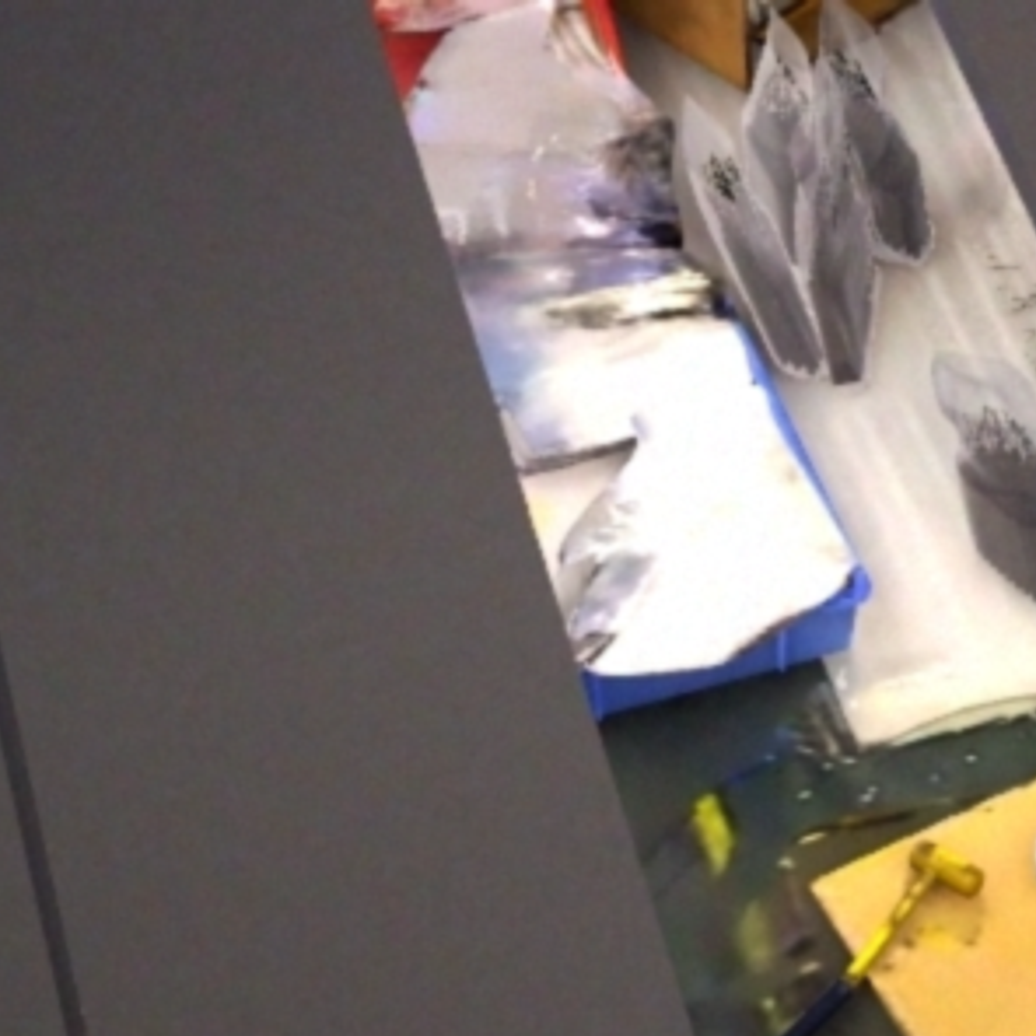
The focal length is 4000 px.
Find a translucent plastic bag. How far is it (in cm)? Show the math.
Position in the image: (841, 218)
Edges: (803, 115), (867, 388)
Span in pixels = √((867 − 803)² + (388 − 115)²) = 280 px
Actual span ≈ 24.0 cm
Depth = focal length × actual span ÷ span in pixels = 4000 × 24.0 ÷ 280 = 342.9 cm
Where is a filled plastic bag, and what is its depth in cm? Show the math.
Position in the image: (736, 222)
Edges: (683, 105), (815, 377)
Span in pixels = √((815 − 683)² + (377 − 105)²) = 302 px
Actual span ≈ 25.6 cm
Depth = focal length × actual span ÷ span in pixels = 4000 × 25.6 ÷ 302 = 339.1 cm
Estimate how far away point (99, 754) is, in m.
1.700
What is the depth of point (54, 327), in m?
1.883
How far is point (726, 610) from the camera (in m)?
3.055
